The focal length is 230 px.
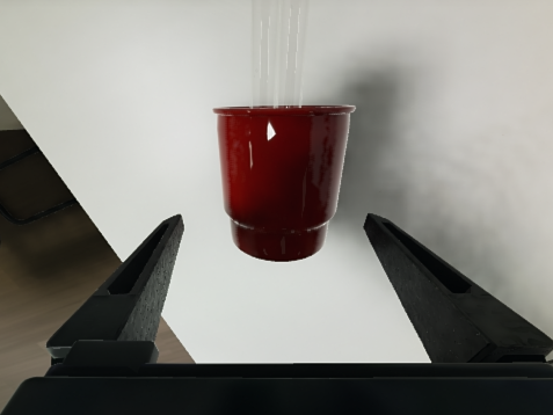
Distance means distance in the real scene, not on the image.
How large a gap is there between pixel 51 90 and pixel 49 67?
0.016 m

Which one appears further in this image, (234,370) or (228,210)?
(228,210)

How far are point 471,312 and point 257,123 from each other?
0.330 ft

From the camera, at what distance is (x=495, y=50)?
17.7 cm

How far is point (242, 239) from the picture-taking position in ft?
0.477

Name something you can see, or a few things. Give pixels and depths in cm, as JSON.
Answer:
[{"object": "dark red cup", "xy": [282, 203], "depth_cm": 12.3}, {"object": "empty test tube", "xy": [260, 50], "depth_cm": 14.3}, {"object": "clear cylinder", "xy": [293, 31], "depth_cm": 14.2}]

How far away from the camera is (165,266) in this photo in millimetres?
91

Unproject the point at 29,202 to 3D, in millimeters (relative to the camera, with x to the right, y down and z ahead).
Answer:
(-1107, -24, 925)

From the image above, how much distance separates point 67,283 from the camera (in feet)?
3.601

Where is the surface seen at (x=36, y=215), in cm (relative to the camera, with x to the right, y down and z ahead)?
(-107.6, 3.3, 92.8)

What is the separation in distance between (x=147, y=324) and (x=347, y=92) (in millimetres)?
187

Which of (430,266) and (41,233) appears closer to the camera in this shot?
(430,266)

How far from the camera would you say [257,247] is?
0.463ft

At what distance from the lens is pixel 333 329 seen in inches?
10.60

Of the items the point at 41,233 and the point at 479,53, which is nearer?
the point at 479,53

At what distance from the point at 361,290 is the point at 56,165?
0.306m

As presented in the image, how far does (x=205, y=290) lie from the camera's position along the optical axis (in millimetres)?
237

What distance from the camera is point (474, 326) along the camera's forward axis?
69 mm
